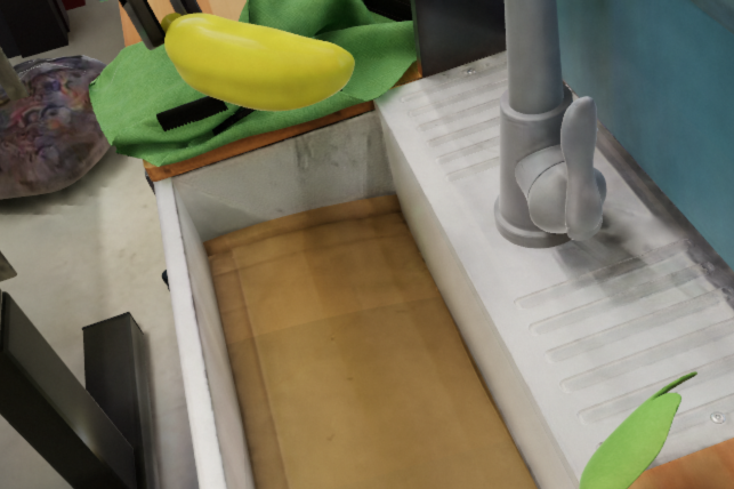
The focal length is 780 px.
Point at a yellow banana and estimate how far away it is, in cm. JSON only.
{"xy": [251, 78], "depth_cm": 32.2}
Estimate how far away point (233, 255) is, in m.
0.573
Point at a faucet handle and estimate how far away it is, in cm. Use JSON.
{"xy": [573, 199], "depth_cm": 34.3}
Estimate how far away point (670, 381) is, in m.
0.348
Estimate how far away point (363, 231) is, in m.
0.584
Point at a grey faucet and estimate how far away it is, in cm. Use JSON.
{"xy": [529, 94], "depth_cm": 35.6}
